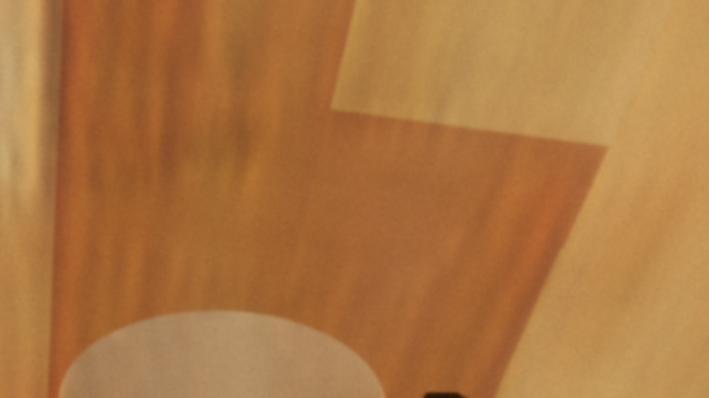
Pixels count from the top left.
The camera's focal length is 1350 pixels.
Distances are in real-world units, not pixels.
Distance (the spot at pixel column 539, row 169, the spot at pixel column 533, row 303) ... 23 mm.
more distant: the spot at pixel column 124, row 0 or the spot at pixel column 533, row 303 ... The spot at pixel column 533, row 303.
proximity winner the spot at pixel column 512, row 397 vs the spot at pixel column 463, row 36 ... The spot at pixel column 463, row 36.
